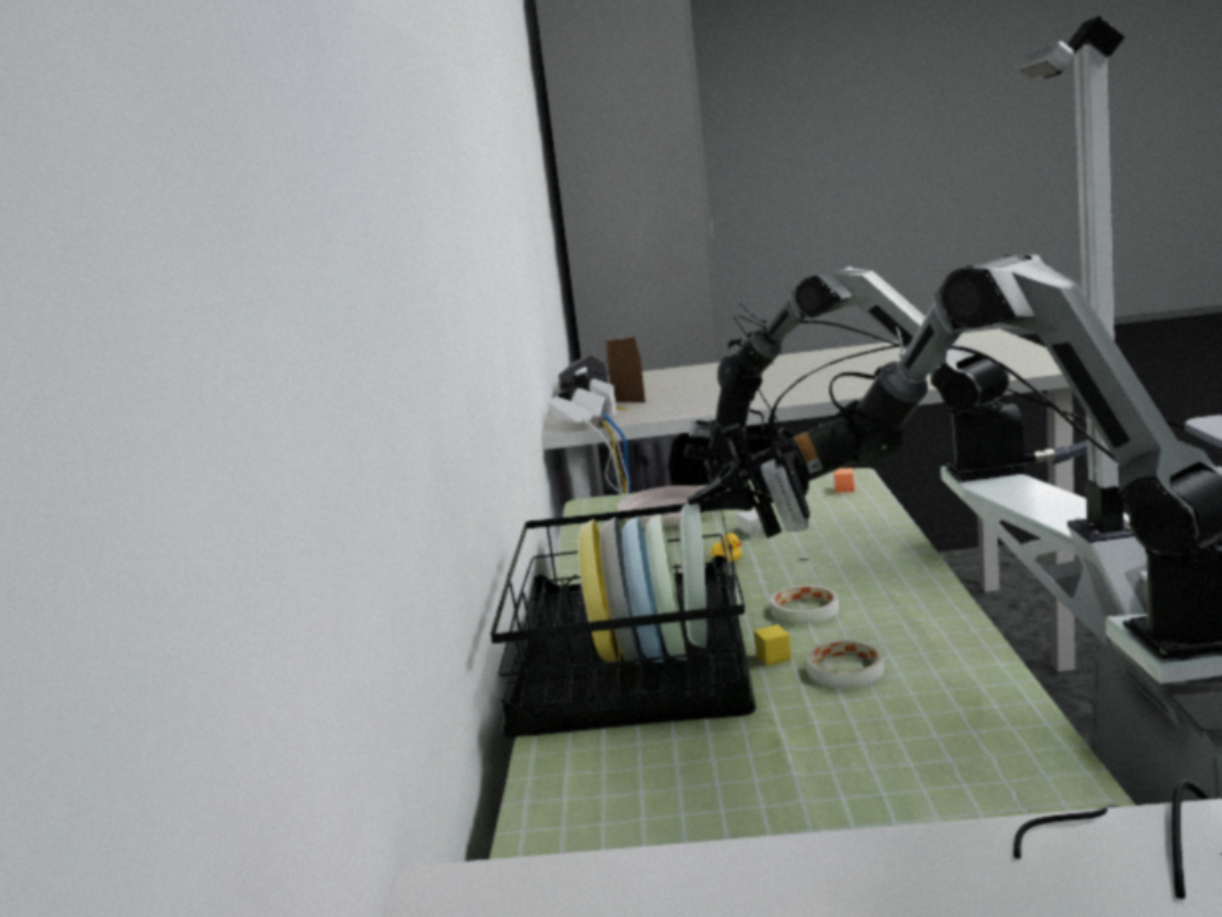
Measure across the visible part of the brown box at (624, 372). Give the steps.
True size ~ 15.3 cm
Edges: (620, 337), (629, 402)
Size in the image = sqrt((629 - 620)**2 + (402 - 337)**2) = 66 px
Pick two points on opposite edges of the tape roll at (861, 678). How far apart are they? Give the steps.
True size ~ 8.9 cm
Edges: (807, 663), (883, 663)
Size in the image = 883 - 807 = 76 px
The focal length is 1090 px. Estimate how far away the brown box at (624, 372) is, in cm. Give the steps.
Distance from the camera = focal length * true size / size in the image = 1090 * 15.3 / 66 = 252.7 cm
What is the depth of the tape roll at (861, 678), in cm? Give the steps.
Distance from the camera = focal length * true size / size in the image = 1090 * 8.9 / 76 = 127.6 cm
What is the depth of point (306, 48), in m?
0.874
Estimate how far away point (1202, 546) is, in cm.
99.0
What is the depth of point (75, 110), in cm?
49.1
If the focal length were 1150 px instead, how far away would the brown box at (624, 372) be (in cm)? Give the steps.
Distance from the camera = focal length * true size / size in the image = 1150 * 15.3 / 66 = 266.6 cm
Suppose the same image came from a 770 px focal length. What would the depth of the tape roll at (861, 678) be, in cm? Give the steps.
Distance from the camera = focal length * true size / size in the image = 770 * 8.9 / 76 = 90.2 cm
